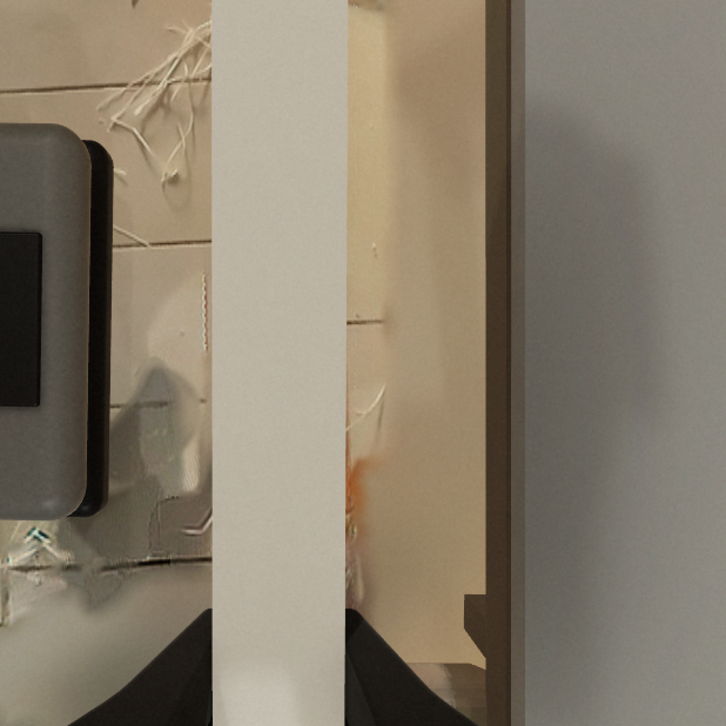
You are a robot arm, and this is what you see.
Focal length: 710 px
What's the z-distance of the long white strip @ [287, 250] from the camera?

8.8 cm.

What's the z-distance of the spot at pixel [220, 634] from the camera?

8.6 cm.

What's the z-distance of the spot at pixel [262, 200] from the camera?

8.8 cm.

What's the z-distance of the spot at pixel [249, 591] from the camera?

8.6 cm.

